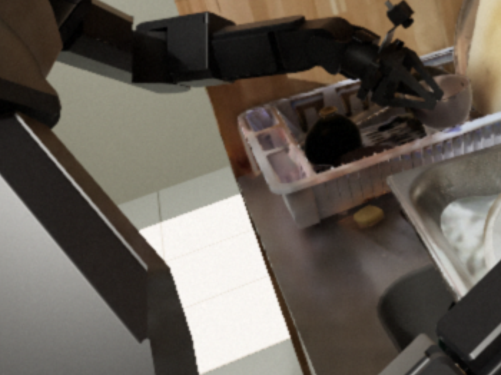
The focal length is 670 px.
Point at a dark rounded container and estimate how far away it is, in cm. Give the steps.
Location: (347, 135)
Opposite edges: (316, 160), (348, 117)
Size in pixels = √((348 − 316)² + (160 − 117)²) = 54 px
Real size ≈ 10.0 cm
Distance from the camera = focal length × real size ÷ size in pixels = 670 × 10.0 ÷ 54 = 124.1 cm
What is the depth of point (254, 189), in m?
1.278
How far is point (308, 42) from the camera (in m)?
0.961
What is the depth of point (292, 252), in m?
1.032
